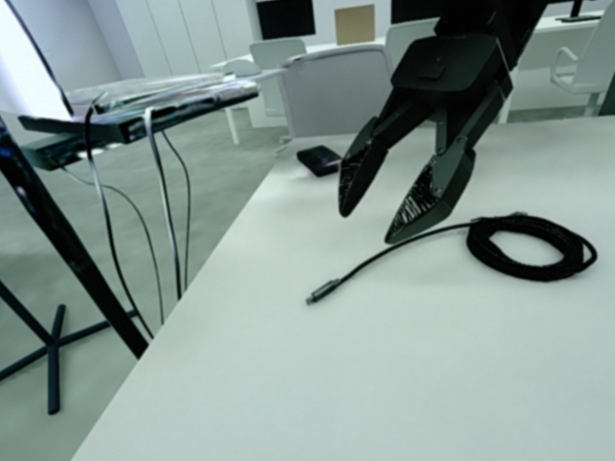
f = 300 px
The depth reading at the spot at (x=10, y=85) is 37.7 centimeters.
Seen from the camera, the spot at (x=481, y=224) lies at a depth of 32.6 centimeters.
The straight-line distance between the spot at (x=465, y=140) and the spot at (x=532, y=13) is 15.4 centimeters.
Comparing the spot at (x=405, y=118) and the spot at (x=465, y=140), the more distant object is the spot at (x=405, y=118).
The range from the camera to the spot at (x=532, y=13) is 24.8 centimeters.
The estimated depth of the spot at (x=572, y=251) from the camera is 27.5 centimeters.
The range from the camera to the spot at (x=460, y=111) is 23.1 centimeters.
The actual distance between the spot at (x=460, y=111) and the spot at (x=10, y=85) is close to 51.1 centimeters.
